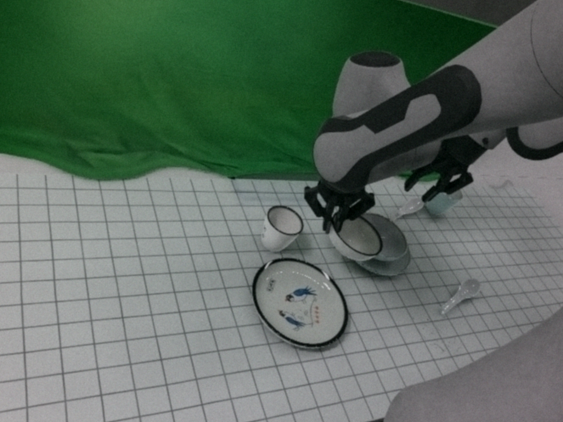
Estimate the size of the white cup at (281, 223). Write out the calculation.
Actual span ~ 9.1 cm
Edge pixels: (262, 243), (295, 210)
Span in the image = sqrt((295 - 262)**2 + (243 - 210)**2) = 47 px
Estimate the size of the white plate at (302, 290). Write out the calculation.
Actual span ~ 18.8 cm
Edge pixels: (262, 265), (337, 340)
Span in the image = sqrt((337 - 262)**2 + (340 - 265)**2) = 106 px
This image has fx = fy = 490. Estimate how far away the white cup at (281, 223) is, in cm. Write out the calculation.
Distance = focal length * actual span / span in the image = 490 * 9.1 / 47 = 94.9 cm
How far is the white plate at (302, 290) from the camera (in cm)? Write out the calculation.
Distance = focal length * actual span / span in the image = 490 * 18.8 / 106 = 86.9 cm
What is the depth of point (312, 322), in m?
0.877
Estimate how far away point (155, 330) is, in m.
0.765
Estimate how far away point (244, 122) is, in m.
1.047
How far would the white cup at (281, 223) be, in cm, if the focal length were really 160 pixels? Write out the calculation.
Distance = focal length * actual span / span in the image = 160 * 9.1 / 47 = 31.0 cm
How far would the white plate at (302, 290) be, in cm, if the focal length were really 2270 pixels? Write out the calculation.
Distance = focal length * actual span / span in the image = 2270 * 18.8 / 106 = 402.6 cm
